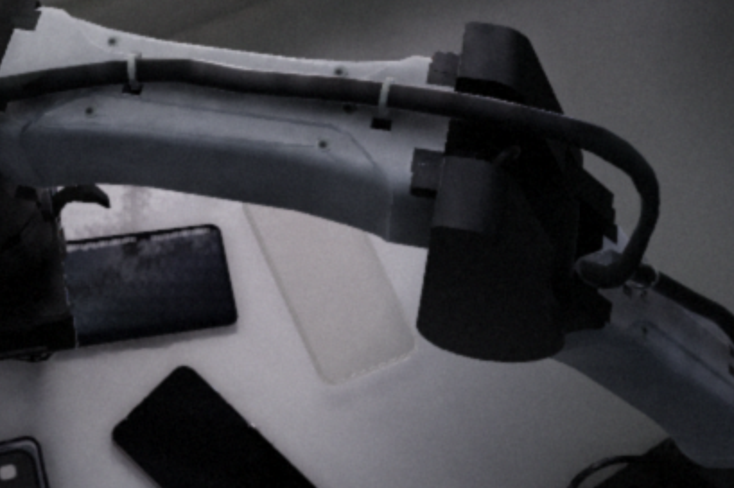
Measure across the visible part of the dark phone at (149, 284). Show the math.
Real size ≈ 7.5 cm
Opposite edges: (142, 231), (157, 337)
Size in pixels = √((157 - 142)² + (337 - 231)²) = 107 px
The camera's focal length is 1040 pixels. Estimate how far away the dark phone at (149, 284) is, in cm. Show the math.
Depth = focal length · real size / size in pixels = 1040 · 7.5 / 107 = 72.9 cm
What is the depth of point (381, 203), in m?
0.391
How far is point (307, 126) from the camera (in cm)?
38.8
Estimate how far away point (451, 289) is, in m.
0.409
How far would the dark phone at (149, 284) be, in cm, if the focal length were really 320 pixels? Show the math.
Depth = focal length · real size / size in pixels = 320 · 7.5 / 107 = 22.4 cm
